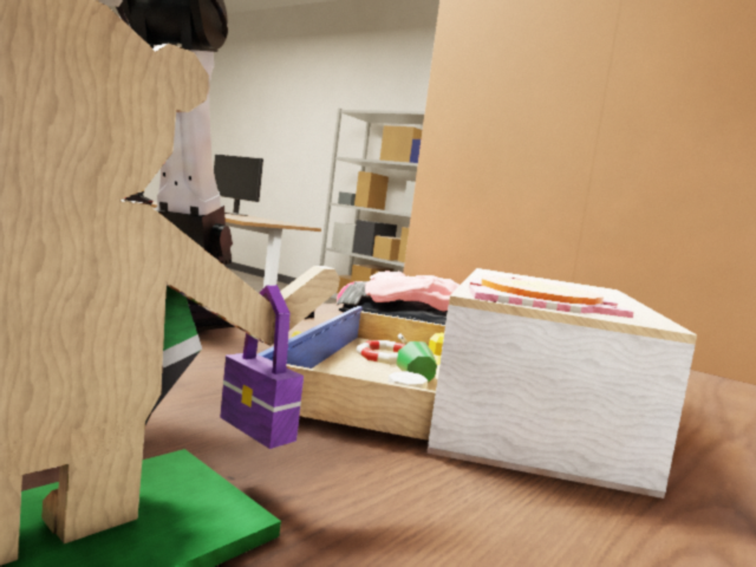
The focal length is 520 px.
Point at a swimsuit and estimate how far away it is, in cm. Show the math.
Position in the image: (475, 284)
Endpoints: (469, 287), (632, 314)
Span in the image = sqrt((632 - 469)^2 + (314 - 287)^2) = 165 px
True span: about 14.2 cm
Depth = focal length * true span / span in the image = 520 * 14.2 / 165 = 44.8 cm
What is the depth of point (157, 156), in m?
0.26
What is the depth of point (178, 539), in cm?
27.5
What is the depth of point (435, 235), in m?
1.16
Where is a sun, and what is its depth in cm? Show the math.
Position in the image: (581, 294)
Endpoints: (480, 280), (603, 299)
Span in the image = sqrt((603 - 480)^2 + (299 - 280)^2) = 124 px
True span: about 11.0 cm
Depth = focal length * true span / span in the image = 520 * 11.0 / 124 = 46.1 cm
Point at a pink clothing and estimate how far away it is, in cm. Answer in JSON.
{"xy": [417, 285], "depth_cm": 94.2}
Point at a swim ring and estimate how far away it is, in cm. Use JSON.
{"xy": [373, 349], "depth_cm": 69.1}
